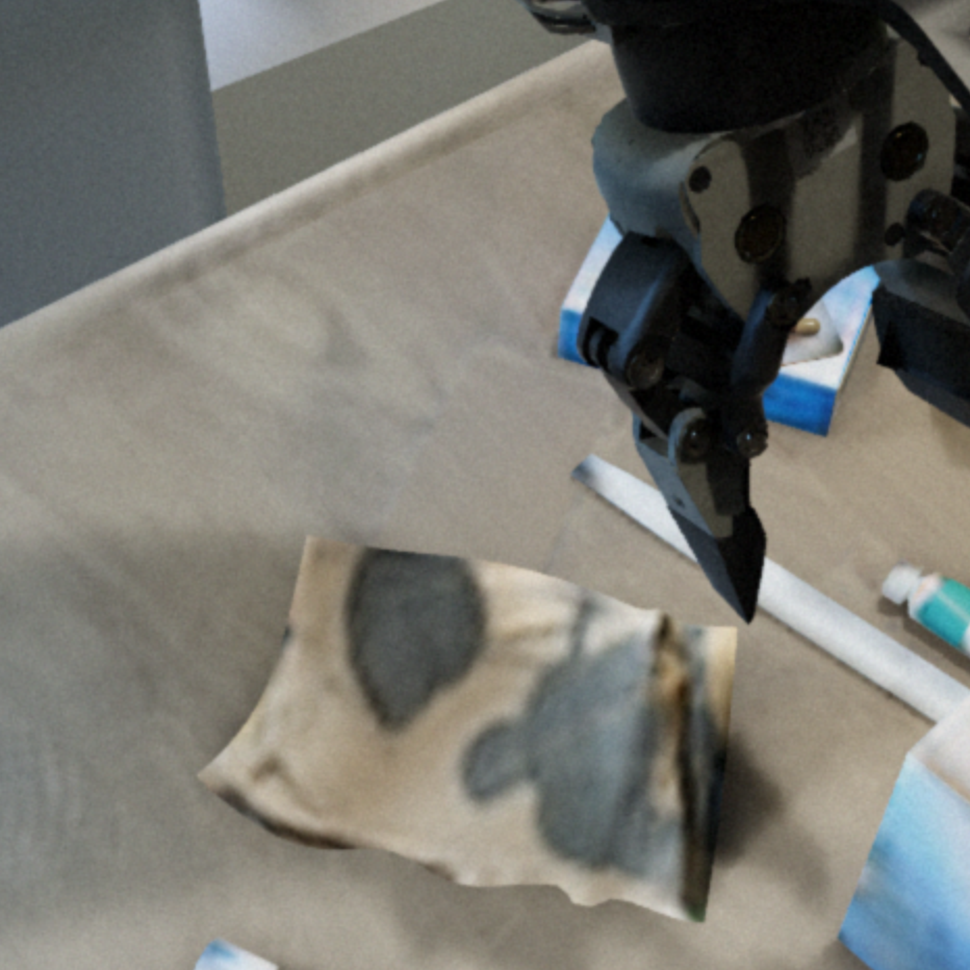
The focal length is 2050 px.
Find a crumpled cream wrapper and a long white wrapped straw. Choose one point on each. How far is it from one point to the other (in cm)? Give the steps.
Crumpled cream wrapper: at (575, 700), depth: about 65.3 cm
Long white wrapped straw: at (821, 625), depth: about 69.0 cm
Gap across the image: about 8.8 cm
Depth gap = 69.0 - 65.3 = 3.7 cm
Straight-line distance = sqrt(gap across the image^2 + depth gap^2) = sqrt(8.8^2 + 3.7^2) = 9.5 cm
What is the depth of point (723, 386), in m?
0.45
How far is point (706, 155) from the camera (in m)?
0.42
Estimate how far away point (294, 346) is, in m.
0.77
